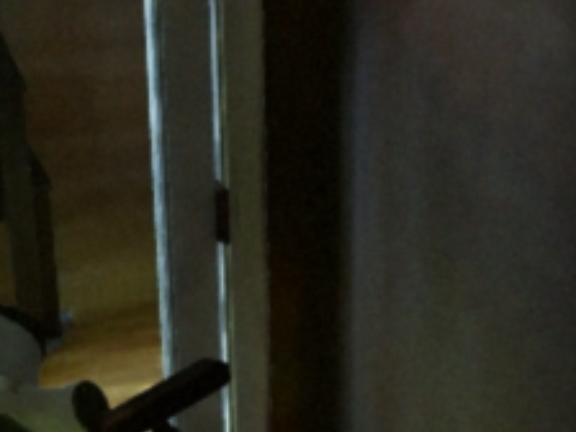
How far away does the point at (245, 191) sit from the point where this was shot? It's about 2.5 meters away.
So how far away from us is the point at (513, 50) in this picture? Approximately 1.8 meters.
How far away does the point at (266, 63) sit from the point where this was shot? Looks like 2.5 meters.
Compute the depth of the point at (245, 52) in camera coordinates. Approximately 2.4 meters.
Using depth, how far is the point at (245, 52) from the point at (389, 153)? Best guess: 0.3 meters.
If you stretched a string from the point at (266, 63) straight to the point at (81, 420), how long would it be? 0.7 meters or so.
Which is more close to camera, the point at (81, 420) or the point at (389, 153)? The point at (81, 420), it seems.
